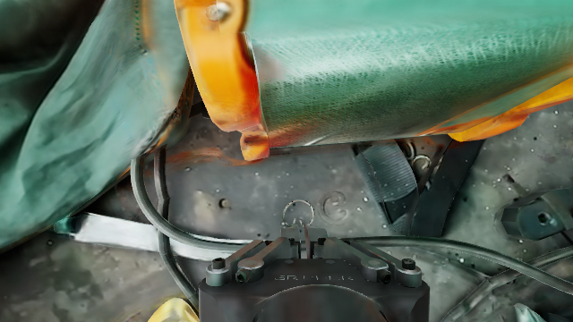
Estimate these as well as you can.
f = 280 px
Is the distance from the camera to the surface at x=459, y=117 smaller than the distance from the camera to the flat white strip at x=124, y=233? yes
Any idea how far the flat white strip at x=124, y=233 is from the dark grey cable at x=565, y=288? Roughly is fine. 0.40 meters
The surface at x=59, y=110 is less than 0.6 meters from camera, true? yes
